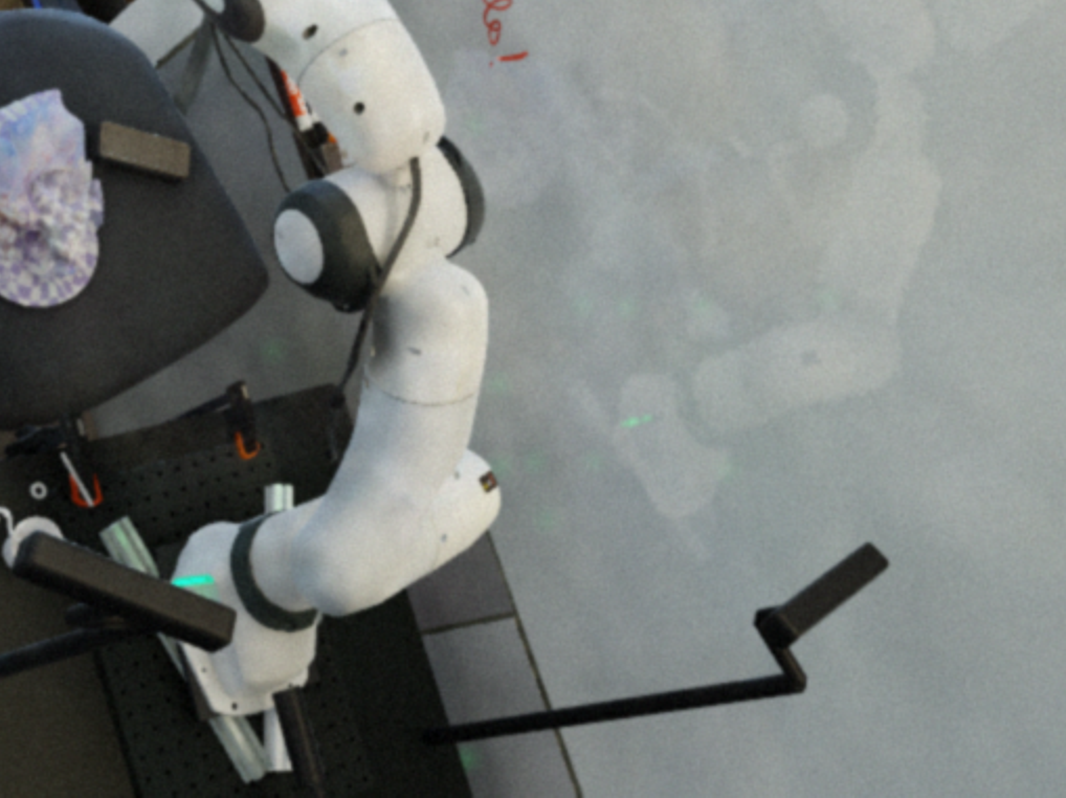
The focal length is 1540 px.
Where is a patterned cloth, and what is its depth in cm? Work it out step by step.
Pixel: (53, 214)
Edge pixels: (3, 106), (24, 305)
Span in pixels = sqrt((24 - 3)^2 + (305 - 106)^2) = 200 px
Real span: about 24.2 cm
Distance from the camera = focal length * real span / span in pixels = 1540 * 24.2 / 200 = 186.3 cm
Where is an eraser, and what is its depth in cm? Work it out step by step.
Pixel: (170, 158)
Edge pixels: (92, 140), (188, 166)
Span in pixels = sqrt((188 - 92)^2 + (166 - 140)^2) = 99 px
Real span: about 12.9 cm
Distance from the camera = focal length * real span / span in pixels = 1540 * 12.9 / 99 = 200.7 cm
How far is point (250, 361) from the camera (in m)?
2.359
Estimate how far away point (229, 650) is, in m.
1.718
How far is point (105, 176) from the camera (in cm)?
200.7
